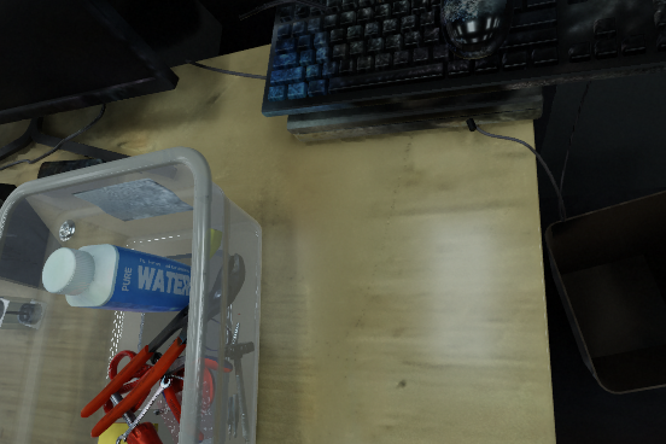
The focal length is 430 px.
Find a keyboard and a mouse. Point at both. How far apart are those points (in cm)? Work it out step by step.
Keyboard: at (564, 5), depth ≈ 36.9 cm
Mouse: at (466, 35), depth ≈ 35.2 cm
Offset in the image plane ≈ 9.4 cm
Depth offset = 36.9 - 35.2 = 1.7 cm
Total distance = √(offset in the image plane² + depth offset²) = √(9.4² + 1.7²) = 9.6 cm
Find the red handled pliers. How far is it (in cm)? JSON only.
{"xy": [142, 356], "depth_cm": 47.6}
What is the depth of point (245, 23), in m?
1.734
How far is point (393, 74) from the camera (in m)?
0.407
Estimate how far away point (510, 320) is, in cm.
37.7
